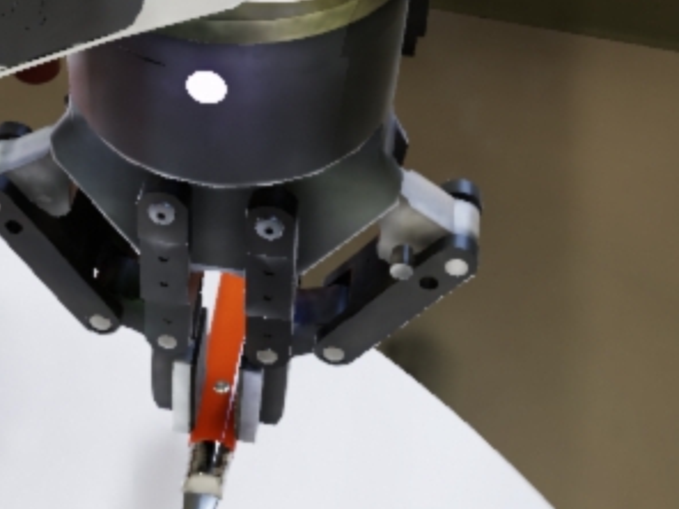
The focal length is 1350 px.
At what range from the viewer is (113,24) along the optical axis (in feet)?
0.748

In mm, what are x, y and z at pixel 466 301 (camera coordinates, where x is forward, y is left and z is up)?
(1541, -144, -53)

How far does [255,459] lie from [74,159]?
0.177 m

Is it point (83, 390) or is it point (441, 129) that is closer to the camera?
point (83, 390)

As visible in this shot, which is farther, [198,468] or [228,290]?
[228,290]

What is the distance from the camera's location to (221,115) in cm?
27.0

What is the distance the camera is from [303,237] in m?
0.329

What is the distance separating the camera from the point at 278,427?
47.6 centimetres

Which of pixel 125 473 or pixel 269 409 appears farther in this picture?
pixel 125 473

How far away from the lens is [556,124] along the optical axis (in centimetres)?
177.7

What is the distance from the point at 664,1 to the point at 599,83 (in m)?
0.149

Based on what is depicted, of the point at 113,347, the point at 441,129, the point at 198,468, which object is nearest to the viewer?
the point at 198,468

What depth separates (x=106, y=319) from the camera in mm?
358

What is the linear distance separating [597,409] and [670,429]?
7.8 centimetres

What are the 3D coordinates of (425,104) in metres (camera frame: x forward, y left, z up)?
(1.780, -0.112, 0.196)

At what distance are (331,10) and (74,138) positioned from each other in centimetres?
8.5

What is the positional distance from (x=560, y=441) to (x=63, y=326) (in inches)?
38.97

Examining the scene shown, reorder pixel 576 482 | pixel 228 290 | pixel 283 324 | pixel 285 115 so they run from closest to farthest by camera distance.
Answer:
pixel 285 115 < pixel 283 324 < pixel 228 290 < pixel 576 482

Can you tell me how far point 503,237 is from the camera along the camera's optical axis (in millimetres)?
1620

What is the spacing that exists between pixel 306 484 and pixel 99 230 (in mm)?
142

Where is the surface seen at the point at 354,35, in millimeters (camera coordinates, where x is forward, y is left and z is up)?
(268, -3, 43)

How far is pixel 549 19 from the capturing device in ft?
6.309

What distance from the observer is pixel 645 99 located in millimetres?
1832
